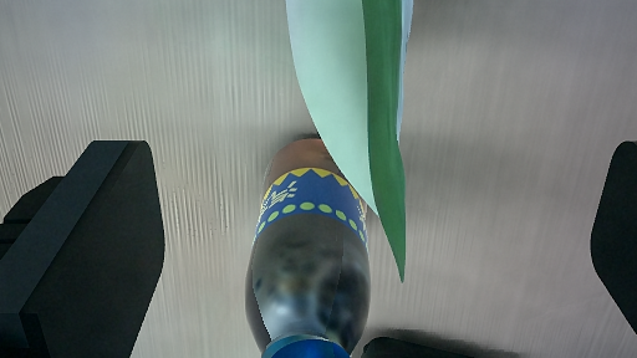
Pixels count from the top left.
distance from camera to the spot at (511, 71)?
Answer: 31.3 cm or so.
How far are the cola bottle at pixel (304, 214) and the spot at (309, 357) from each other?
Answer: It comes to 6.8 cm.
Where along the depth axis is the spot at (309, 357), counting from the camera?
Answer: About 20.7 cm from the camera.
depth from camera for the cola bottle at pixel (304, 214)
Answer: It's about 25.7 cm away.
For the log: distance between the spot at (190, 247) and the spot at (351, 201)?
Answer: They're about 13.2 cm apart.
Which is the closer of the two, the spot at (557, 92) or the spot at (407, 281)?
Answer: It looks like the spot at (557, 92) is nearer.
